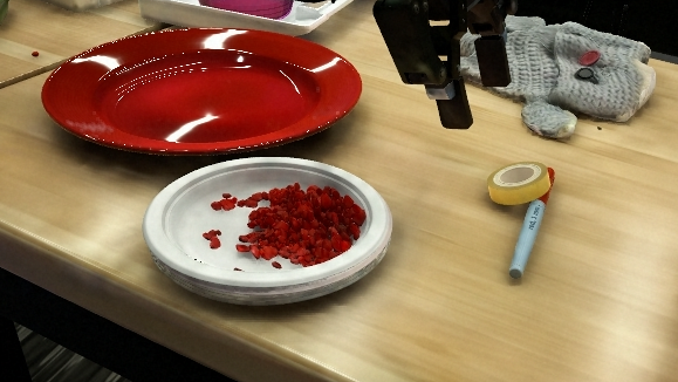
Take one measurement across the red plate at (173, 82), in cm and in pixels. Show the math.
True span ≈ 25.6 cm
Edges: (41, 91), (361, 91)
Span in pixels = 361 - 41 = 320 px
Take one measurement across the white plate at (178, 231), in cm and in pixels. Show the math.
True span ≈ 15.2 cm
Edges: (142, 222), (387, 222)
Span in pixels = 387 - 142 = 245 px
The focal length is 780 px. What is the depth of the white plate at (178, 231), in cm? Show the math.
Distance from the camera = focal length × true span / span in pixels = 780 × 15.2 / 245 = 48.4 cm
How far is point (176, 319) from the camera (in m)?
0.469
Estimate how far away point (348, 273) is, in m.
0.466
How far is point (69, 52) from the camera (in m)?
0.759
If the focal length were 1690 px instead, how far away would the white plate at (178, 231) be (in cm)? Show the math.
Distance from the camera = focal length × true span / span in pixels = 1690 × 15.2 / 245 = 104.8 cm
